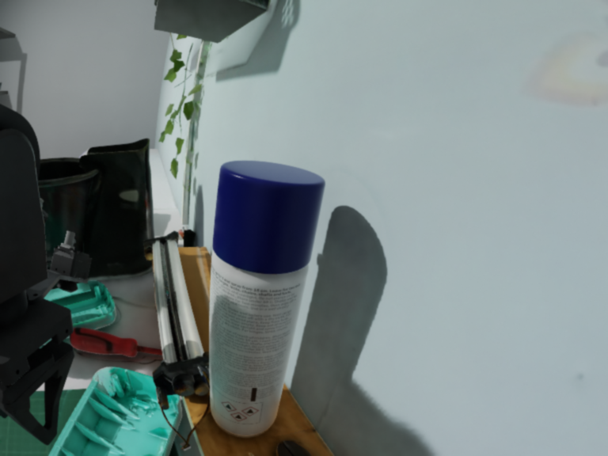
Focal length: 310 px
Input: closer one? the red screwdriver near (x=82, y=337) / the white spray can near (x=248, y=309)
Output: the white spray can
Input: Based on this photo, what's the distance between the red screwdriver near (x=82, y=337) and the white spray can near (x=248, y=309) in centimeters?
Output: 29.6 cm
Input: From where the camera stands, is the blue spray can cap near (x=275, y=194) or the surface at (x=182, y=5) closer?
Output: the blue spray can cap near (x=275, y=194)
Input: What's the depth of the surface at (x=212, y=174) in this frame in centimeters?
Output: 47.3 cm
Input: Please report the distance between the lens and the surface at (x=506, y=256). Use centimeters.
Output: 10.2 cm
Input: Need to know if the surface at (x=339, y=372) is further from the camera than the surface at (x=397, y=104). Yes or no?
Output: yes
